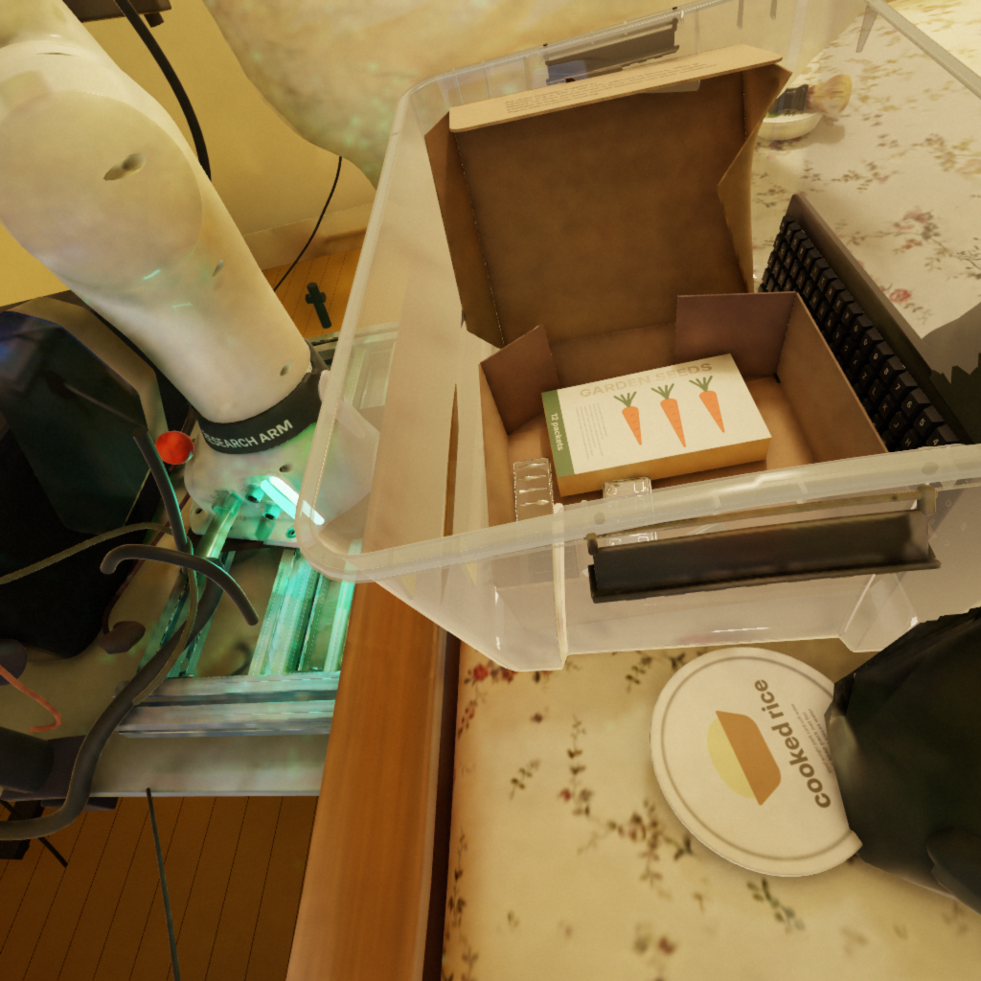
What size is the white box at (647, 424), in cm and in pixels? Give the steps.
Real size ≈ 18.8 cm
Edge pixels: (549, 443), (755, 404)
Size in the image = √((755 - 549)² + (443 - 404)²) = 210 px
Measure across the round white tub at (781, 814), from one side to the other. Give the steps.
Real size ≈ 10.5 cm
Edge pixels: (657, 780), (829, 750)
Size in the image = √((829 - 657)² + (780 - 750)²) = 175 px
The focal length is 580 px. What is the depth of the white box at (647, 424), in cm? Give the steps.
Distance from the camera = focal length · real size / size in the image = 580 · 18.8 / 210 = 51.9 cm
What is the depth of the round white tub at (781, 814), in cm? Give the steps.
Distance from the camera = focal length · real size / size in the image = 580 · 10.5 / 175 = 34.8 cm
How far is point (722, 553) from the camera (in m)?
0.223
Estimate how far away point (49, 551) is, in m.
0.582
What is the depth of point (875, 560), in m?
0.214
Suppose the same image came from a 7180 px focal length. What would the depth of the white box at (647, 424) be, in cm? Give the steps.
Distance from the camera = focal length · real size / size in the image = 7180 · 18.8 / 210 = 642.8 cm
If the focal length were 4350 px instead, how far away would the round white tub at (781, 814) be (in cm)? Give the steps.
Distance from the camera = focal length · real size / size in the image = 4350 · 10.5 / 175 = 261.0 cm
